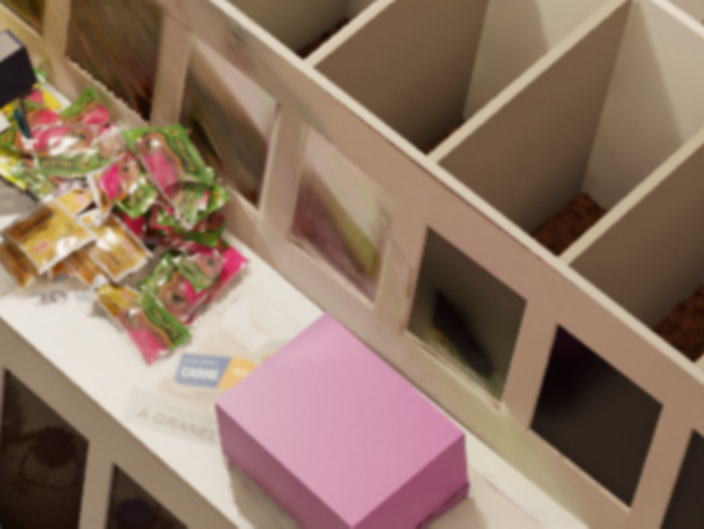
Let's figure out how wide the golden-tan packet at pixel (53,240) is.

0.09 m

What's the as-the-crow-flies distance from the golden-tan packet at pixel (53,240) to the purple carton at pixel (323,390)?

0.45 m

